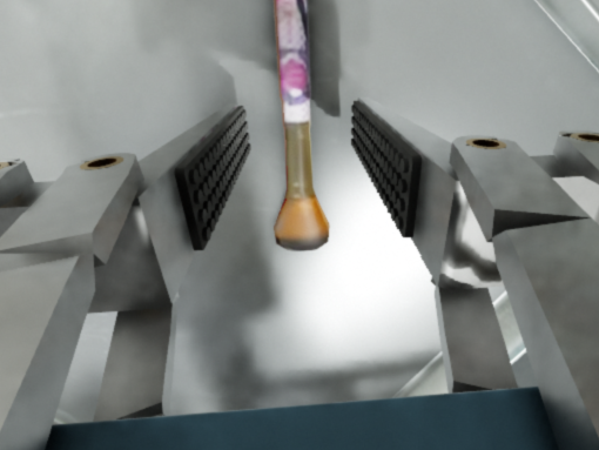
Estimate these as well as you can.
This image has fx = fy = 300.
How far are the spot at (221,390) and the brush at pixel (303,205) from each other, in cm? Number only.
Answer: 14.3
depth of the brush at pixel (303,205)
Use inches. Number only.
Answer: 6.5
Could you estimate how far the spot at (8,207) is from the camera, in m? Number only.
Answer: 0.048
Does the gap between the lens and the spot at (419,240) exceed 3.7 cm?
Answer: Yes
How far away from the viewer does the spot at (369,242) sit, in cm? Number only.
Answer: 17.9
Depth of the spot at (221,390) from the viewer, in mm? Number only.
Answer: 222
